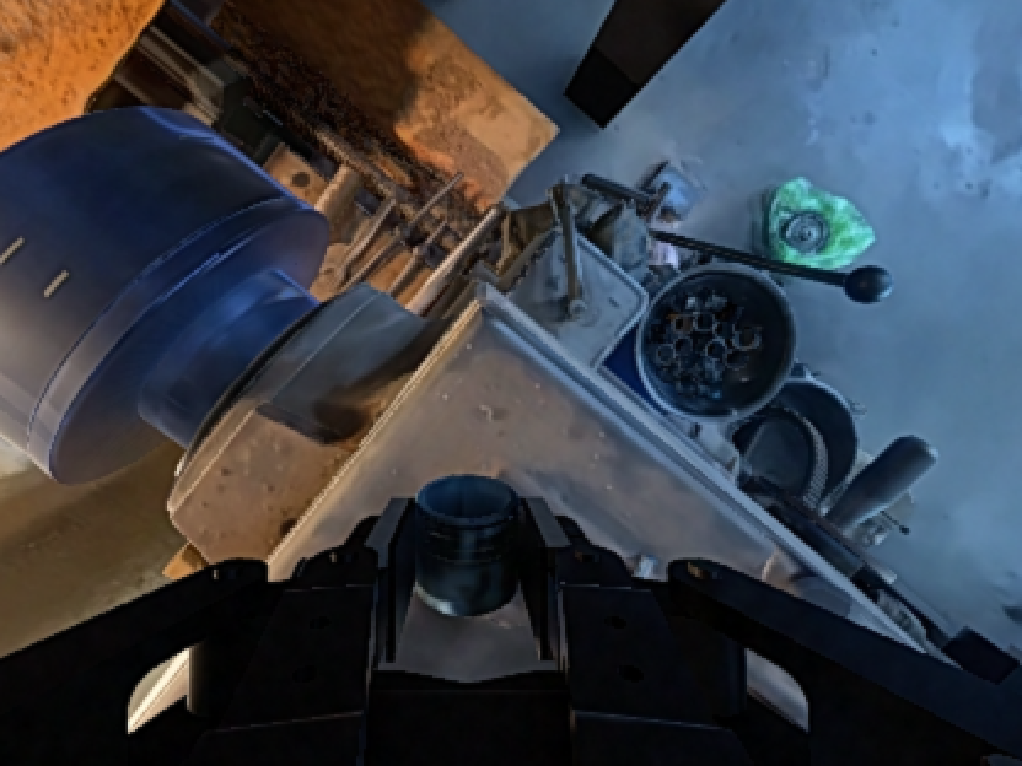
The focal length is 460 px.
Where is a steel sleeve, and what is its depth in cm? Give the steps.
Location: (482, 583)
Edge pixels: (468, 474), (468, 616)
Size in the image = 616 - 474 = 142 px
Physical size ≈ 3.6 cm
Distance from the camera = focal length * physical size / size in the image = 460 * 3.6 / 142 = 11.7 cm
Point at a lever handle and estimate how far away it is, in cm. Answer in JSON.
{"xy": [880, 286], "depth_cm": 49.0}
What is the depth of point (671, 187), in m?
1.165
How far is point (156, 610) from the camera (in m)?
0.066
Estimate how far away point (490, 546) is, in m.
0.112
